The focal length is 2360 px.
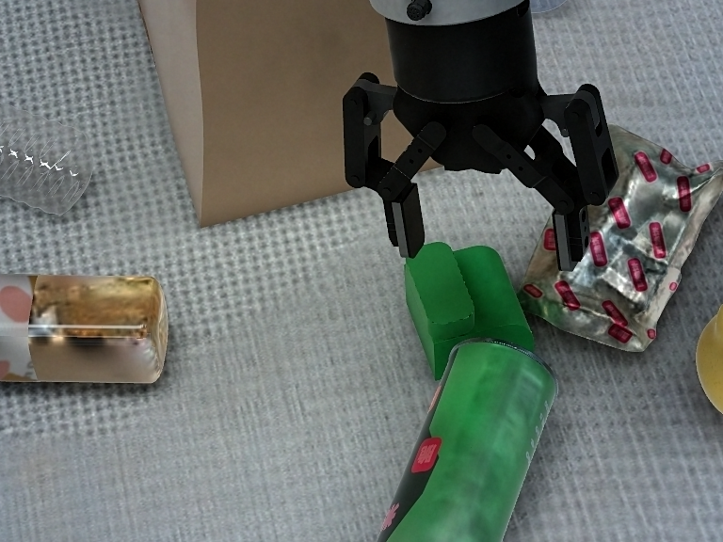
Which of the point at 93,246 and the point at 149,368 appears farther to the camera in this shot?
the point at 93,246

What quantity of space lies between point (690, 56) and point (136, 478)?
18.72 inches

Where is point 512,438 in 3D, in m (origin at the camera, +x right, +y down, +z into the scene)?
(0.085, 0.094, 1.323)

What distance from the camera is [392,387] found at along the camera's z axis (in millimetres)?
1418

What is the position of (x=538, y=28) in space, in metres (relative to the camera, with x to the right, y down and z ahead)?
(0.119, -0.164, 1.591)

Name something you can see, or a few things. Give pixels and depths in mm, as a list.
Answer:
- green can [485, 477]: 1303 mm
- golden brown bottle [41, 314]: 1395 mm

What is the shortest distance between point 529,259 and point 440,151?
0.235 meters

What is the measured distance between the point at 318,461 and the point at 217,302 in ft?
0.445

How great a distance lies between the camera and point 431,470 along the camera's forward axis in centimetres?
130.5

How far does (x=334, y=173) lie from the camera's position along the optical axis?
4.904 ft

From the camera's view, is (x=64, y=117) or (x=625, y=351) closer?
(x=625, y=351)

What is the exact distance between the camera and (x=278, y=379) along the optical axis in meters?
1.425

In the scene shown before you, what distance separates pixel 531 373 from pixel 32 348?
29.6cm

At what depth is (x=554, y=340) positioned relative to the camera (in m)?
1.433

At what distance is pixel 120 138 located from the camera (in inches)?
61.04

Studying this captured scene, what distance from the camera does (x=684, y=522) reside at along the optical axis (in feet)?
4.425

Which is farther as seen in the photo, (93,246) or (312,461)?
(93,246)

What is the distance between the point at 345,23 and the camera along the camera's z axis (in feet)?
4.575
